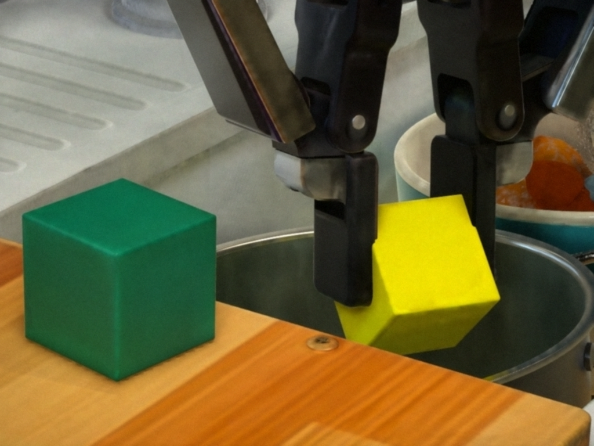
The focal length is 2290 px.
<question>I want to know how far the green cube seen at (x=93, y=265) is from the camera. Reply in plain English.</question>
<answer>Measured from the camera, the green cube seen at (x=93, y=265) is 0.466 m away.</answer>
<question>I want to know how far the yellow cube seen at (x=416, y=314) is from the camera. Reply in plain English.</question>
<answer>Measured from the camera, the yellow cube seen at (x=416, y=314) is 0.548 m away.</answer>
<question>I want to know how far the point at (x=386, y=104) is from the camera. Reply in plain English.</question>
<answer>Measured from the camera, the point at (x=386, y=104) is 0.718 m away.</answer>
